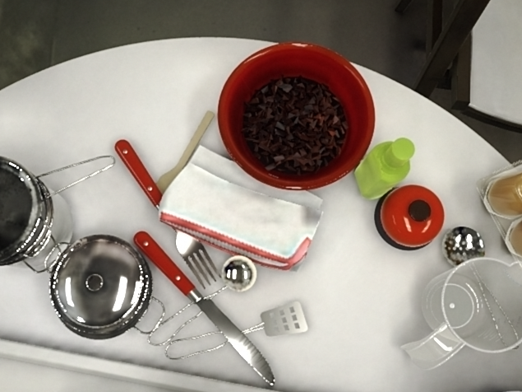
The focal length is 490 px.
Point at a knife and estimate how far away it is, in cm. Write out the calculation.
Location: (237, 336)
Endpoints: (136, 233), (274, 378)
Apparent span = √((274 - 136)² + (378 - 233)²) = 200 px
True span ≈ 20.8 cm
Distance from the camera = focal length × true span / apparent span = 490 × 20.8 / 200 = 51.0 cm
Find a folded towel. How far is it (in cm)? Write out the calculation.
Location: (219, 198)
Endpoints: (172, 181), (311, 241)
Apparent span = √((311 - 172)² + (241 - 181)²) = 151 px
True span ≈ 15.7 cm
Distance from the camera = focal length × true span / apparent span = 490 × 15.7 / 151 = 50.9 cm
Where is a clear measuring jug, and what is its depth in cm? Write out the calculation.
Location: (456, 296)
Endpoints: (456, 266), (476, 349)
Apparent span = √((476 - 456)² + (349 - 266)²) = 85 px
True span ≈ 8.6 cm
Distance from the camera = focal length × true span / apparent span = 490 × 8.6 / 85 = 49.6 cm
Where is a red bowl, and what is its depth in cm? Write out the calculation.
Location: (302, 134)
Endpoints: (222, 141), (370, 91)
Apparent span = √((370 - 222)² + (141 - 91)²) = 156 px
True span ≈ 16.3 cm
Distance from the camera = focal length × true span / apparent span = 490 × 16.3 / 156 = 51.2 cm
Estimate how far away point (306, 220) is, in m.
0.50
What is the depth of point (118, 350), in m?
0.51
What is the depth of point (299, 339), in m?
0.51
